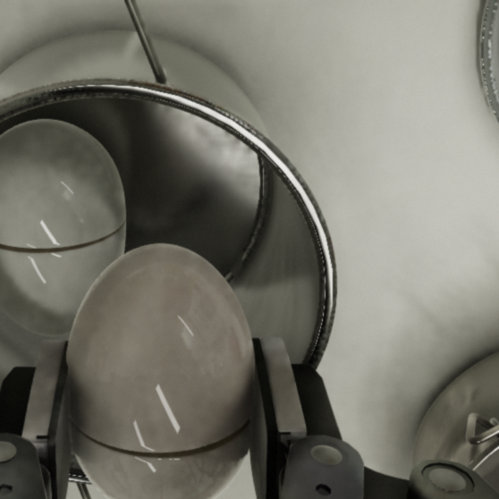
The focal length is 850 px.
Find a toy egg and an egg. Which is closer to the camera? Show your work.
Toy egg: at (25, 194), depth ≈ 19.9 cm
Egg: at (150, 452), depth ≈ 15.8 cm
Compare the depths: 15.8 < 19.9
Closer to the camera: egg
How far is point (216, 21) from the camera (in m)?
0.22
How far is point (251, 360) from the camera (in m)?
0.17
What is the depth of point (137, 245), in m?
0.25
